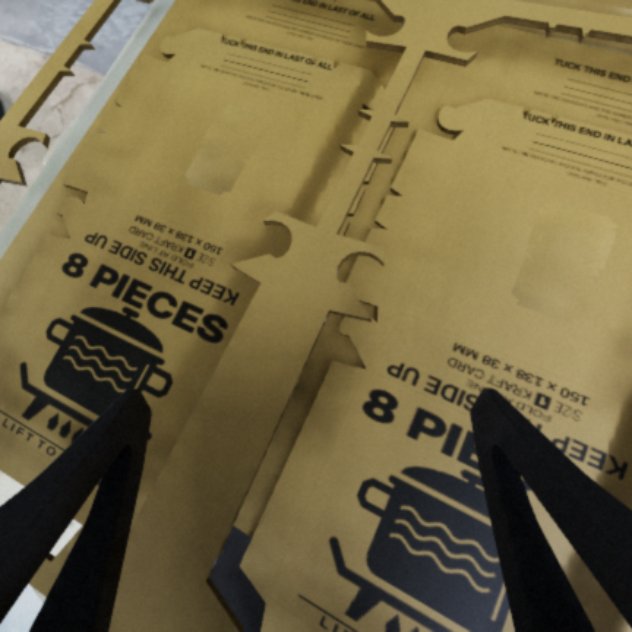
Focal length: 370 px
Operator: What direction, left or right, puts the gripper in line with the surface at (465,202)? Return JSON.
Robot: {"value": "right"}
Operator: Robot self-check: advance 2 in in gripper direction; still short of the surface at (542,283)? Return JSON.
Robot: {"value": true}
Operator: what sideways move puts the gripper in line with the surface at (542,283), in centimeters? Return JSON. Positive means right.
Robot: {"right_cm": 14.4}
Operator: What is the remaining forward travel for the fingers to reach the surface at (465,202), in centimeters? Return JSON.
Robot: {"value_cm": 16.8}
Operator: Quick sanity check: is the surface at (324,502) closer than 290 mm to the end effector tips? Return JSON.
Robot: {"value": true}
